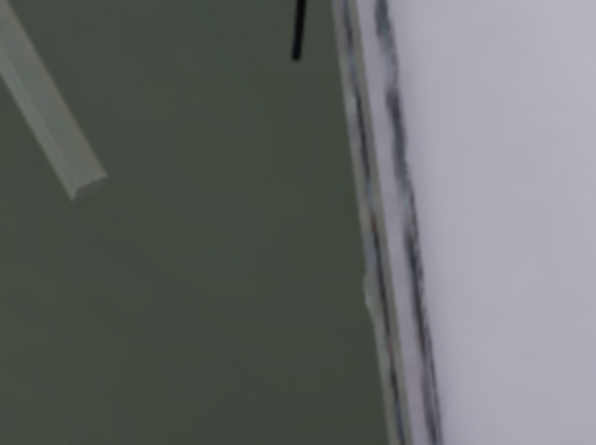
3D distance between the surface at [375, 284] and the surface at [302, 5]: 0.2 m.
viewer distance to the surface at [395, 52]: 2.3 m.
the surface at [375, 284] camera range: 2.4 m.
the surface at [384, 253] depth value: 2.3 m.
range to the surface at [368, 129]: 2.3 m.
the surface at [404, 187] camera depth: 2.3 m.
